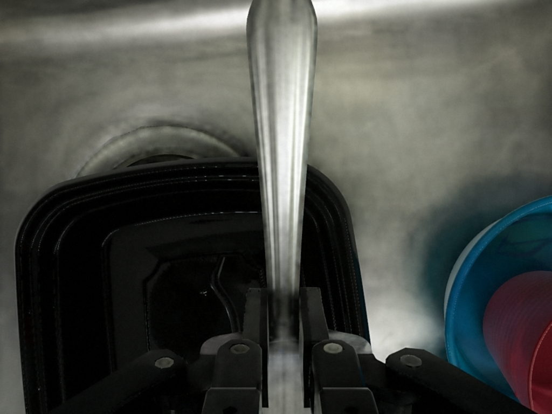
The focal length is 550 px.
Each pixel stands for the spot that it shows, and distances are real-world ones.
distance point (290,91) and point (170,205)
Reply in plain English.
~12.8 cm
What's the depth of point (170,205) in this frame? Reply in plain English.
Roughly 26.7 cm.
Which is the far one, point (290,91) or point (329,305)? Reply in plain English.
Point (329,305) is deeper.
